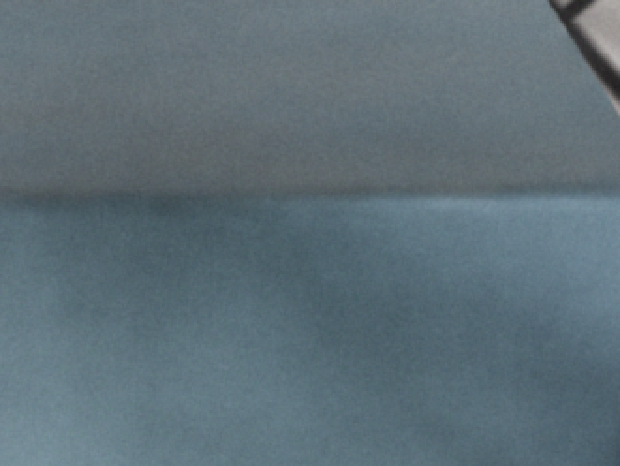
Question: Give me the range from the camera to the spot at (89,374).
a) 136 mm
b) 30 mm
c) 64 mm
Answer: a

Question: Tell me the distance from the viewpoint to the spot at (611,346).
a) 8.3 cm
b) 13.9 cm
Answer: b

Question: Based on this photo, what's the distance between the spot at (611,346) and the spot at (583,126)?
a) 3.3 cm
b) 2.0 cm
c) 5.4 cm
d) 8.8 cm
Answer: b

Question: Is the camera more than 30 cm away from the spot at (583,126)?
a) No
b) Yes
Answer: a

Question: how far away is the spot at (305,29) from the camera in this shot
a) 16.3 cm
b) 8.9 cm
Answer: a

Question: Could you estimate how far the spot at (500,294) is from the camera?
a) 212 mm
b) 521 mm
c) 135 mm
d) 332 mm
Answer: c

